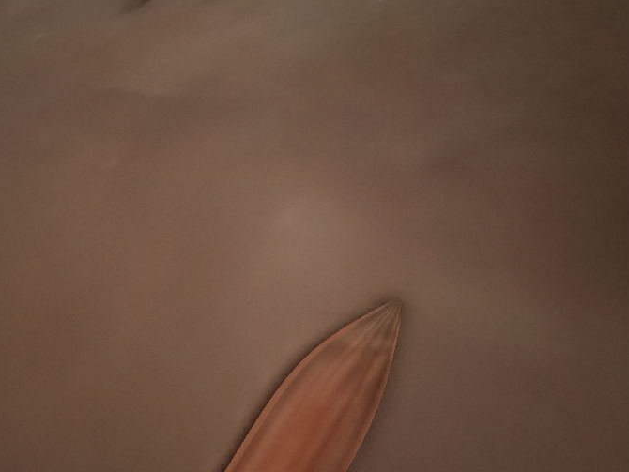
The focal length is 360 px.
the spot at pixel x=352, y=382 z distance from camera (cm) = 17.6
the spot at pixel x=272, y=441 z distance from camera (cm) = 17.3
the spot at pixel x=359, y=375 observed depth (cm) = 17.7
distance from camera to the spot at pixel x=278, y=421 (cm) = 17.6
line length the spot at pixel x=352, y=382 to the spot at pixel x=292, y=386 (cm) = 3.1
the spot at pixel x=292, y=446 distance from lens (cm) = 17.0
